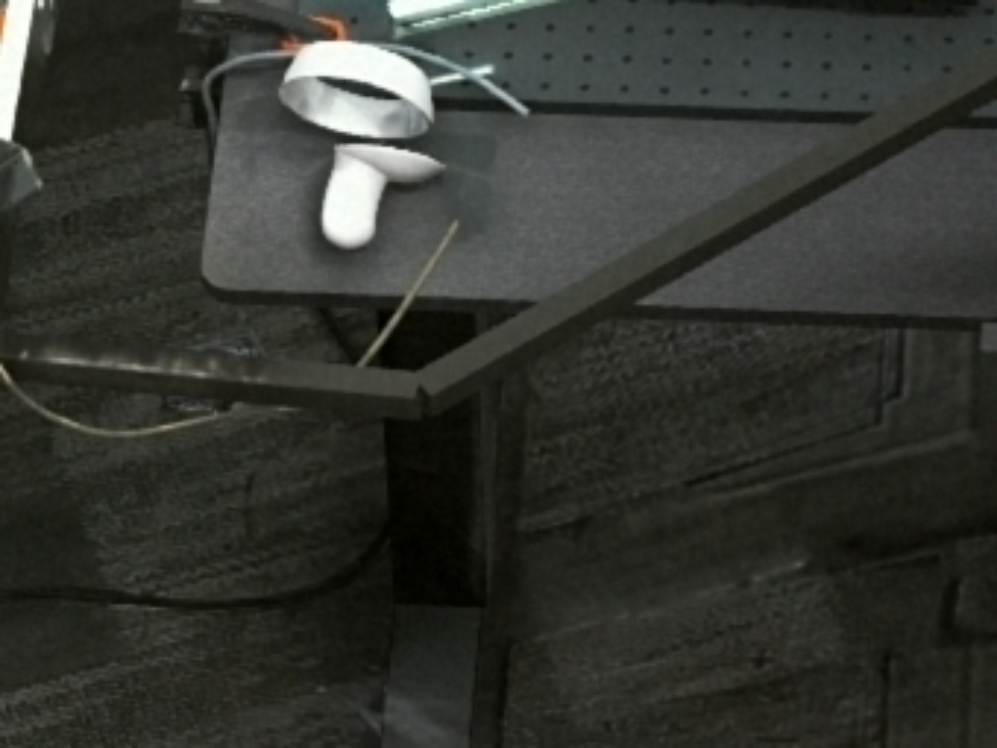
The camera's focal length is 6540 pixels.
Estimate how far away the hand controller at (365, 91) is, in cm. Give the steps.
True size: about 9.5 cm
Opposite edges: (287, 72), (433, 109)
Size in pixels = sqrt((433 - 287)^2 + (109 - 72)^2) = 151 px
Distance = focal length * true size / size in pixels = 6540 * 9.5 / 151 = 411.5 cm
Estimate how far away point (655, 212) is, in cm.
410.7
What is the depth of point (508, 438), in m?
4.950
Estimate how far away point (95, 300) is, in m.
5.077
